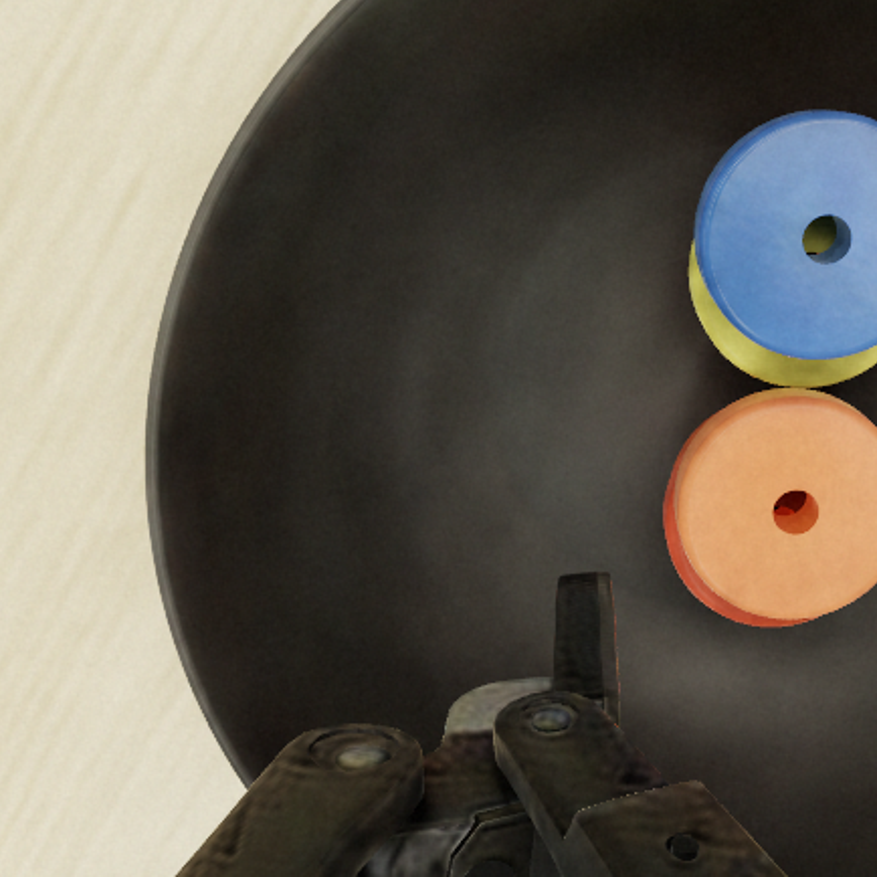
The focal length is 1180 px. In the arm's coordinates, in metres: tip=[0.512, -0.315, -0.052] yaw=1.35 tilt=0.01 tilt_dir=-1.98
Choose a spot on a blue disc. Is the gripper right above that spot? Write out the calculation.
Blue disc: pixel (815, 162)
Where the gripper would land: (762, 563)
Error right in the image: about 0.006 m
Error up in the image: about 0.063 m
Image right, in the arm's axes = (cos(yaw), sin(yaw)) = (cos(1.35), sin(1.35)) = (0.219, 0.976)
Image up, in the arm's axes = (-sin(yaw), cos(yaw)) = (-0.976, 0.219)
Move = error right * image right + error up * image up = 0.006 * (0.219, 0.976) + 0.063 * (-0.976, 0.219) = (-0.060, 0.020) m
Goal = tip + move = (0.512, -0.315) + (-0.060, 0.020) = (0.452, -0.295) m
Distance to move = sqrt((-0.060)^2 + 0.020^2) = 0.063 m
Lined up (within 0.02 m)? 0.063 >= 0.02, so no
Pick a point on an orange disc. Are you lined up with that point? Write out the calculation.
Orange disc: pixel (730, 502)
Where the gripper would land: (762, 563)
Error right in the image: about -0.005 m
Error up in the image: about 0.010 m
Image right, in the arm's axes = (cos(yaw), sin(yaw)) = (cos(1.35), sin(1.35)) = (0.219, 0.976)
Image up, in the arm's axes = (-sin(yaw), cos(yaw)) = (-0.976, 0.219)
Move = error right * image right + error up * image up = -0.005 * (0.219, 0.976) + 0.010 * (-0.976, 0.219) = (-0.011, -0.003) m
Goal = tip + move = (0.512, -0.315) + (-0.011, -0.003) = (0.501, -0.318) m
Distance to move = sqrt((-0.011)^2 + (-0.003)^2) = 0.011 m
Lined up (within 0.02 m)? 0.011 < 0.02, so yes
